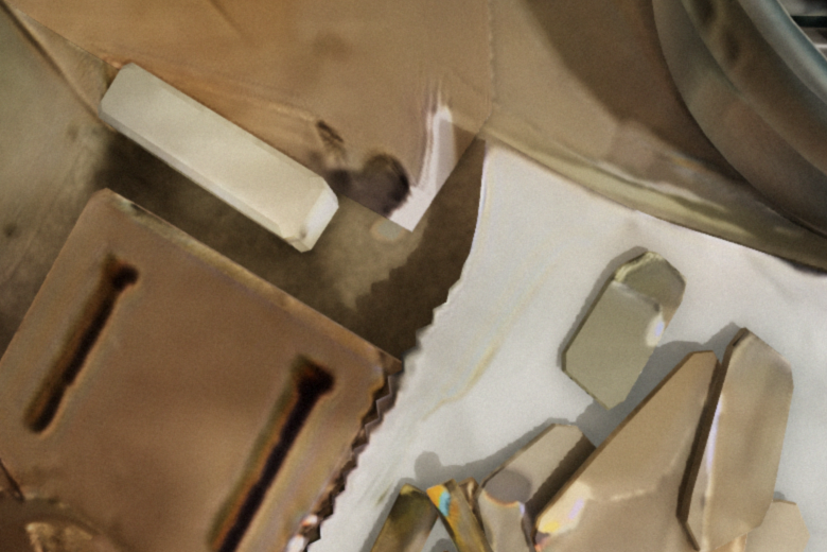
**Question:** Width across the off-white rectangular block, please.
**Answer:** Around 1.4 inches

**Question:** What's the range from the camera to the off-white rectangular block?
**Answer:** Around 10.1 inches

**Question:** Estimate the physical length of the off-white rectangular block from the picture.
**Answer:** Around 5.5 inches

